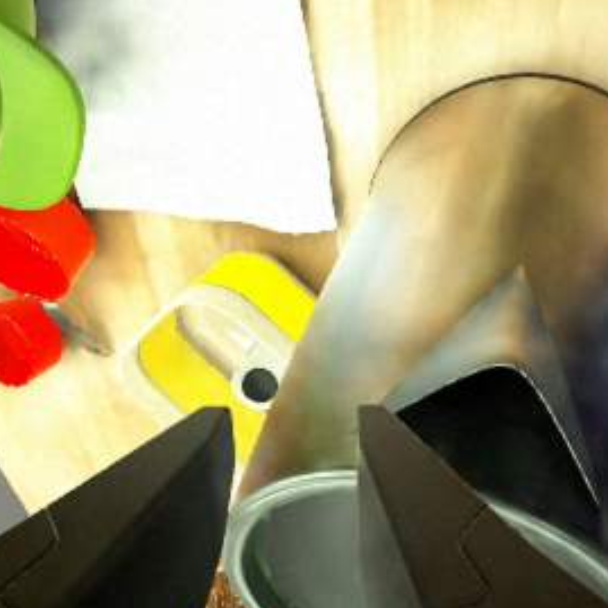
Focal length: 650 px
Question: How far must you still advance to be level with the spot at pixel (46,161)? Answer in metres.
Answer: 0.211 metres

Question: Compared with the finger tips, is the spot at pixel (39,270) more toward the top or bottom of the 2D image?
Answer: Top

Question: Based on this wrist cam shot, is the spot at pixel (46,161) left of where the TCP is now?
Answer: Yes

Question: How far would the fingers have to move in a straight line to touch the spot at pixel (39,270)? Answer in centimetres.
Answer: 39.2 centimetres

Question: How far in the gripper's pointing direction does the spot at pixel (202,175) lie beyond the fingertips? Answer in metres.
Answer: 0.285 metres

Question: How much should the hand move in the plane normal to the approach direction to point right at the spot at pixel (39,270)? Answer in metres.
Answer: Left by 0.198 metres; down by 0.078 metres

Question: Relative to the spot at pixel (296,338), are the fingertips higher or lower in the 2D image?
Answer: Lower

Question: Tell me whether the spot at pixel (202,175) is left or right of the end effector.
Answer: Left

